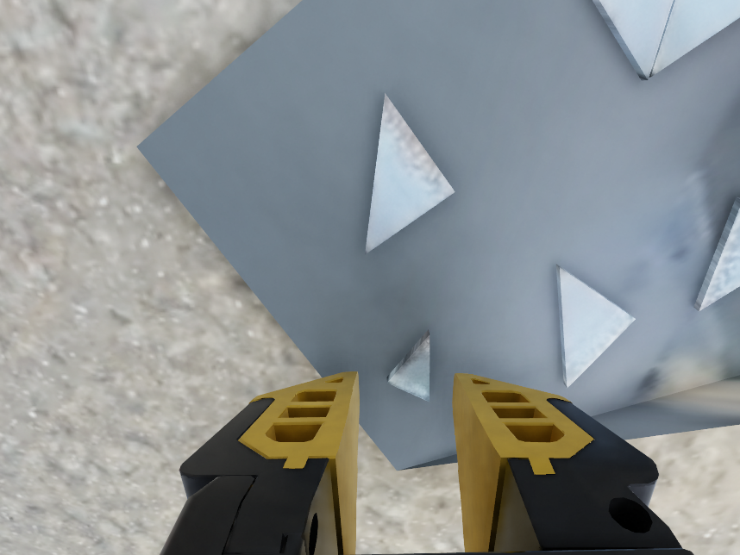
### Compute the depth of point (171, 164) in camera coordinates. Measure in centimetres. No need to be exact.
around 12 cm

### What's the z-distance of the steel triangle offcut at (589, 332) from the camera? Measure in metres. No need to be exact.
around 0.13 m

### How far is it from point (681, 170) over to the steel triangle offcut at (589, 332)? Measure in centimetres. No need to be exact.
around 5 cm

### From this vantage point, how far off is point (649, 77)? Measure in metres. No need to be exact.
around 0.10 m

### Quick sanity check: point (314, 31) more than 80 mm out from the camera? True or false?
true

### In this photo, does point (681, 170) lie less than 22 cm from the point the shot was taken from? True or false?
true

